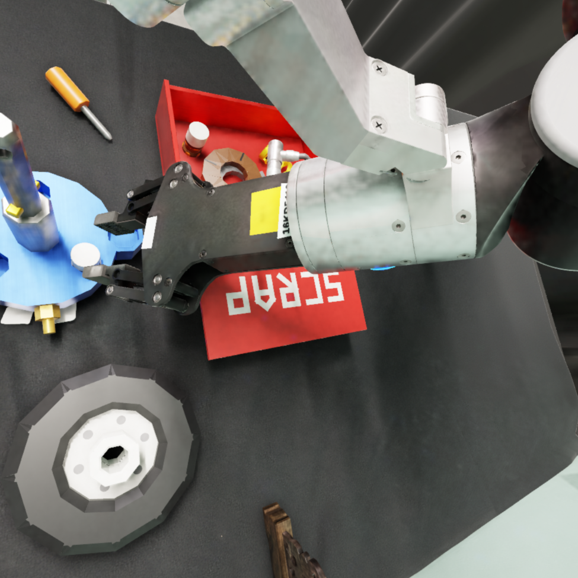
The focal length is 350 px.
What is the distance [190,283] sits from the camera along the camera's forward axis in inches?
8.19

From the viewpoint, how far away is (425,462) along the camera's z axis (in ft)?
1.31

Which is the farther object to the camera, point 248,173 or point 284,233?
point 248,173

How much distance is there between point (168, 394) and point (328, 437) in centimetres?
17.0

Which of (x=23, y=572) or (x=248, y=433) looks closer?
(x=23, y=572)

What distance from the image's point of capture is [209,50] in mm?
381

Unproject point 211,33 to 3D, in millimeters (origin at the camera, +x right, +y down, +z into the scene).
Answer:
(-15, -51, 69)

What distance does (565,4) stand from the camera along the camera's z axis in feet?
0.48

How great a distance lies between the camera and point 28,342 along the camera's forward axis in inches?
9.94

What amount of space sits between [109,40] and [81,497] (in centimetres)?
38.3

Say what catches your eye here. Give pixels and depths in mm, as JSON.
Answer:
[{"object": "wheel", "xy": [62, 447], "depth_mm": 227}, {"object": "dark brown brush rack", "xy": [293, 571], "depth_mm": 274}, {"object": "white-topped cylinder", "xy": [195, 129], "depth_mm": 309}]

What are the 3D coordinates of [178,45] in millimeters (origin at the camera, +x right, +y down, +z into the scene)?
(-116, -254, 363)

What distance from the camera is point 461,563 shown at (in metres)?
0.36

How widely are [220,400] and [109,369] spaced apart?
9.6 centimetres

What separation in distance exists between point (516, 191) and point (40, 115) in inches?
13.61

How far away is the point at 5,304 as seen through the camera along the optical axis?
0.797 feet

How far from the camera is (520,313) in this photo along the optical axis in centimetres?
55.8

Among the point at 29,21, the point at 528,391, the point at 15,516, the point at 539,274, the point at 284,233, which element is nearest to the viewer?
the point at 284,233
